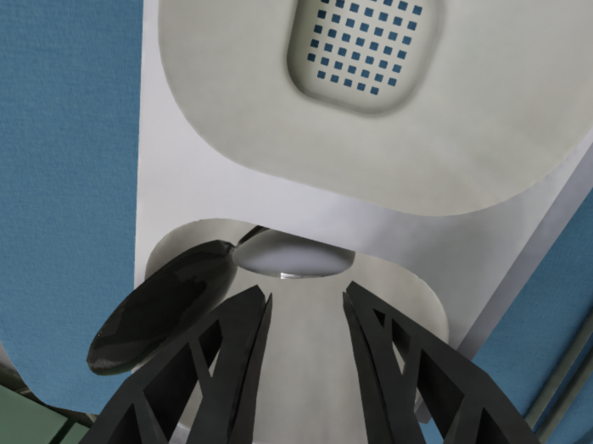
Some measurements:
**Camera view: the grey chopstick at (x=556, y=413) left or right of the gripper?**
Right

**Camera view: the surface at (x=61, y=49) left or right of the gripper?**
Left

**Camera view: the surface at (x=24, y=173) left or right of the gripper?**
Left

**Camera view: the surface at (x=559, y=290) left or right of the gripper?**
Right

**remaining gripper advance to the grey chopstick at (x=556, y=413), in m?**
Roughly 0.06 m

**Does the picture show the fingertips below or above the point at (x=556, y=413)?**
Above

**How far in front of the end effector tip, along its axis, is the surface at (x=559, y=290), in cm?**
Roughly 9 cm

